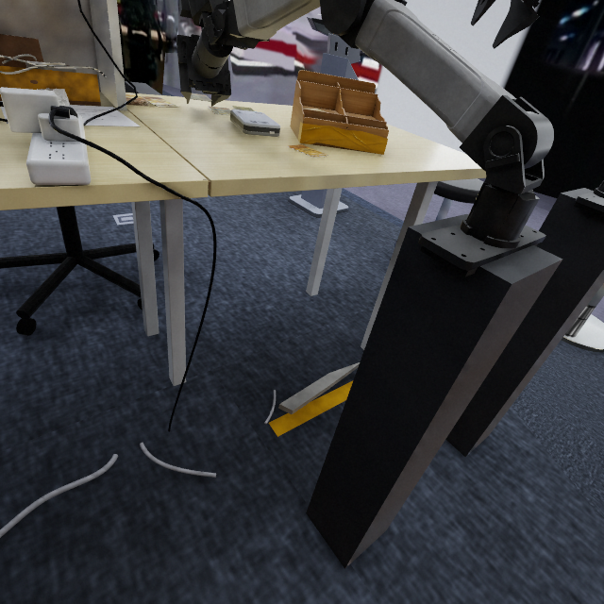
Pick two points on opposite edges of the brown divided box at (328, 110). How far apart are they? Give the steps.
Actual span ≈ 21.1 cm
Edges: (292, 105), (384, 118)
Span in the image = √((384 − 292)² + (118 − 105)²) = 93 px
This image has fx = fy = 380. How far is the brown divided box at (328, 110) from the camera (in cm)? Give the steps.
Depth = focal length × actual span / span in the image = 380 × 21.1 / 93 = 86.2 cm
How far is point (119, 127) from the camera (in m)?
0.667
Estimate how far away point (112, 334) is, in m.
1.278
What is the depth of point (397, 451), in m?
0.593
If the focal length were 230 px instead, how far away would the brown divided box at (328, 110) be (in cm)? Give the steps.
Depth = focal length × actual span / span in the image = 230 × 21.1 / 93 = 52.2 cm
